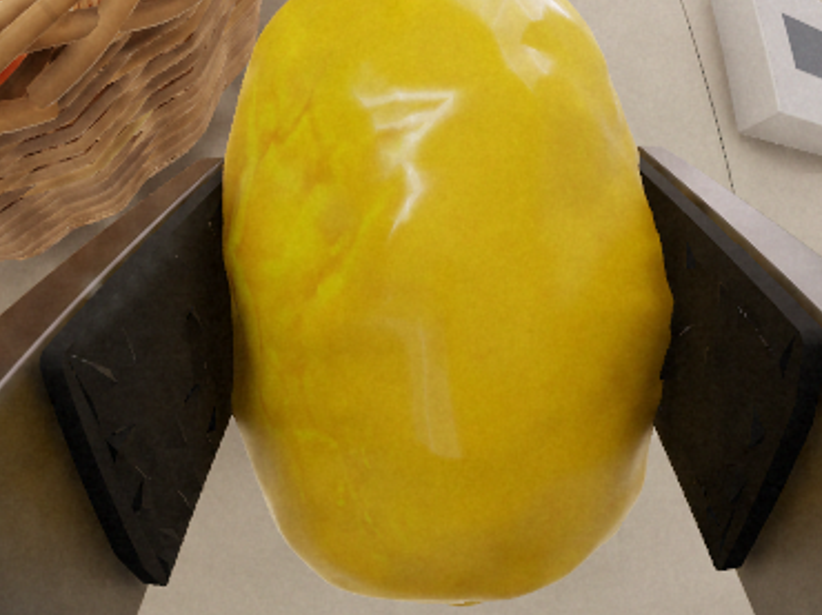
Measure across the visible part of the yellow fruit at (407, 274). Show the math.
Actual span ≈ 4.2 cm
Endpoints: (228, 285), (664, 260)
Span in pixels = √((664 − 228)² + (285 − 260)²) = 437 px
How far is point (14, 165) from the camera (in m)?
0.091
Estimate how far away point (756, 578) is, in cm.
4.1
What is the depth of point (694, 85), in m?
0.251
